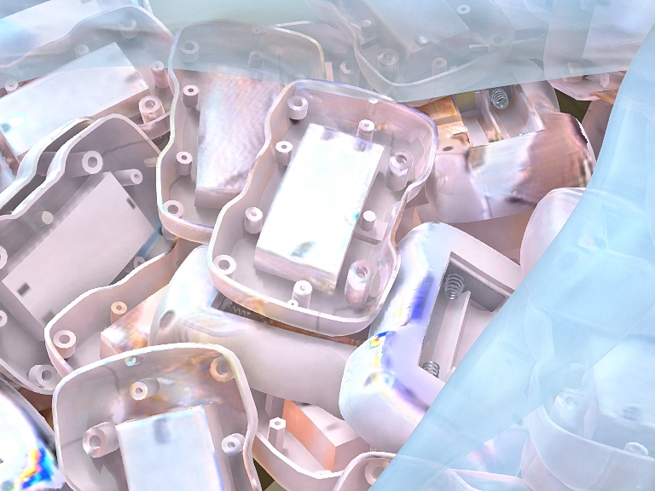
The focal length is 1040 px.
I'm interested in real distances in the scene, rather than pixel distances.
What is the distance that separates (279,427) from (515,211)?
100 millimetres

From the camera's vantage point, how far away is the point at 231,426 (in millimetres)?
291

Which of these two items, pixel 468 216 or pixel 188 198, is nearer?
pixel 468 216

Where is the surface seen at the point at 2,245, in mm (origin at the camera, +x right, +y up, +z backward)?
(-103, 0, -329)

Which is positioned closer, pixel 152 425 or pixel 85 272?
pixel 152 425

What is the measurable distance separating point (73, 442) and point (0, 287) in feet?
0.193

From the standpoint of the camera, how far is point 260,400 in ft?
1.050

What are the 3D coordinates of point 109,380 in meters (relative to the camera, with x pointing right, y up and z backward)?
(-0.062, -0.039, -0.298)

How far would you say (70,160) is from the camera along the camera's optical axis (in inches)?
13.56

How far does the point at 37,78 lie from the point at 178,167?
0.076m

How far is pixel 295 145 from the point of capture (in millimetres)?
350

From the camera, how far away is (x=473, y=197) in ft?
1.064

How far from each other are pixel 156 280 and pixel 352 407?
102 mm

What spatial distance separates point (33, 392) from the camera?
0.335 m

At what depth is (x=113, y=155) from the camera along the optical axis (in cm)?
36.1

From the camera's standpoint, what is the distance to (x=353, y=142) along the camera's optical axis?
0.338m

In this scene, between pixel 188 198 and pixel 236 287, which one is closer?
pixel 236 287

